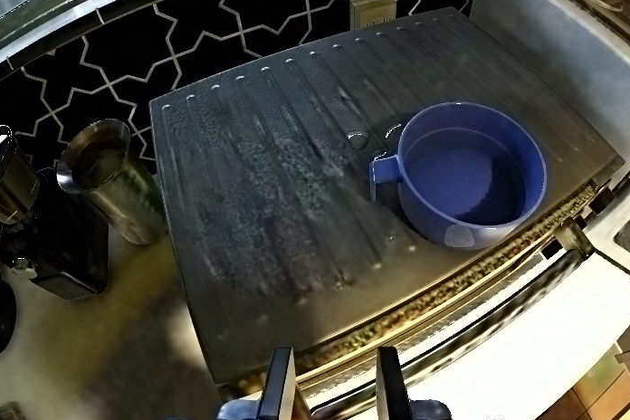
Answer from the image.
[request] Give the distance from the end effector fingertips to the metal container located at (128,193). Answer in cm. Roughly is fine. Reply in plain English.
[reply] It measures 43 cm.
[request] Tell me which way, left or right, the TCP should go for the blue cup located at (443,175). Reply in plain English.
[reply] Right, I think.
[request] For alignment with the spot at pixel (368,331), is a left correction of the hand required? Yes or no?
[reply] no
[request] What planar move lines the claw up with the spot at pixel (213,80), no forward motion? Answer in cm. Roughly is fine. Reply in plain English.
[reply] You'd go 14 cm to the left and 12 cm up.
[request] What direction, left or right, puts the gripper in line with the spot at pixel (380,147)? Reply in plain English.
[reply] Looks like right.
